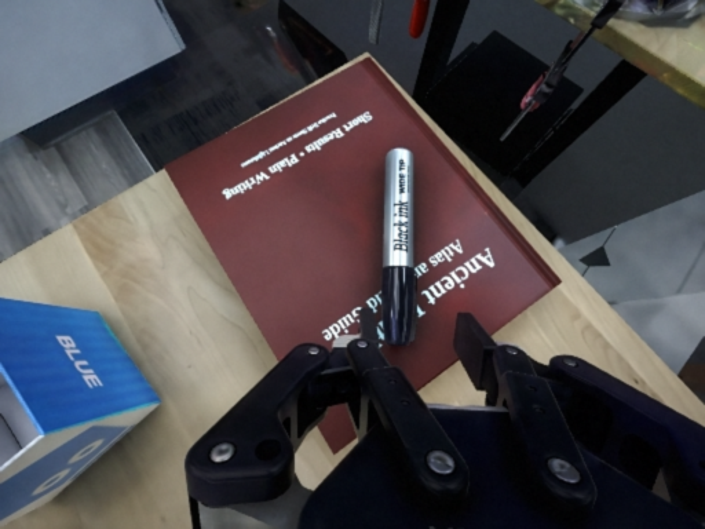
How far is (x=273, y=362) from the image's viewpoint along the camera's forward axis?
0.240 m

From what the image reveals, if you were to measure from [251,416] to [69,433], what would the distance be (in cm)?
14.8

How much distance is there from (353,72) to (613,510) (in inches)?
11.80

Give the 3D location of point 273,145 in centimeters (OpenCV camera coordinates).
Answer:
(-6.3, -9.5, 24.7)

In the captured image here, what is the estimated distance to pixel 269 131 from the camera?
9.85 inches

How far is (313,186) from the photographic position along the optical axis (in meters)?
0.238

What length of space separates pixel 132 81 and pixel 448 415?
1.720 meters

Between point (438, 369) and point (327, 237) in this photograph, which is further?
point (327, 237)

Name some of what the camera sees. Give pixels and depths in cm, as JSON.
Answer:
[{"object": "marker", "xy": [404, 222], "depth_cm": 20.9}]

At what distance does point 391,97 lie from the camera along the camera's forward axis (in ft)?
0.854

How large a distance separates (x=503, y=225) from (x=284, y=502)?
0.221 metres

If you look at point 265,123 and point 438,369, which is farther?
point 265,123

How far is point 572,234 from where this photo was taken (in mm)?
1219

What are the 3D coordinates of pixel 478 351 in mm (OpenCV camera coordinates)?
(54, 37, 133)

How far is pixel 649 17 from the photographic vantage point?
14.02 inches

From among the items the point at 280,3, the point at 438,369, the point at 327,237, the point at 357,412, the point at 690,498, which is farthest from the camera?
the point at 280,3

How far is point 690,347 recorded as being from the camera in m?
0.628

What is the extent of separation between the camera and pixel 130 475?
21.8 cm
